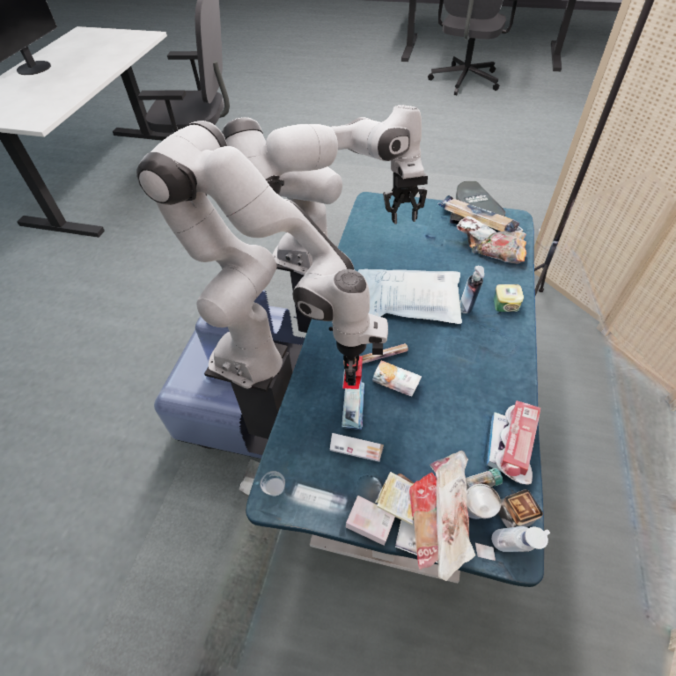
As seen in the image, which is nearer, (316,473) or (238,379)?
(316,473)

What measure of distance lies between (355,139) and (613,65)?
1.217 meters

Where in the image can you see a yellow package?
(389,501)

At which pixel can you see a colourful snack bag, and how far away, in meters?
[504, 246], 1.724 meters

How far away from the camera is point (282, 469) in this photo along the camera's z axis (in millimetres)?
1264

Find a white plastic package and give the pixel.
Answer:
(444, 303)

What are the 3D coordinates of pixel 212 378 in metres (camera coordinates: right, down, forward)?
(-0.485, 0.158, 1.874)

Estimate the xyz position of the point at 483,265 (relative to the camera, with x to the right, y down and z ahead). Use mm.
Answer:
(521, -260, 1733)

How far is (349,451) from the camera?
1.282m

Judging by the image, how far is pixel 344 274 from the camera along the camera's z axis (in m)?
1.047

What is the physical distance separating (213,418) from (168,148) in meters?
1.085

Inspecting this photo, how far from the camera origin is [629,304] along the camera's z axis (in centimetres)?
225.6

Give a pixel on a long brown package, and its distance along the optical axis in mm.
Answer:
(481, 214), 1838 mm

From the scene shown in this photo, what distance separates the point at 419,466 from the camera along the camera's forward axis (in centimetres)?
125.8

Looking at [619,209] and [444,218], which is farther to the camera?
[619,209]

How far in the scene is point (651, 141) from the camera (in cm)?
186.6

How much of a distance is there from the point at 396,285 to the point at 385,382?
37.6cm

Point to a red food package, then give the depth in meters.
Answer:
(427, 546), 1.064 meters

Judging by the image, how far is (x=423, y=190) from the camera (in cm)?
150.7

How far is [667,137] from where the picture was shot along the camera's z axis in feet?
5.945

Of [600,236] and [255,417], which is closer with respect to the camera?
[255,417]

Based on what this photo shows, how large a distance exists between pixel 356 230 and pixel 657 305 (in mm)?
1370
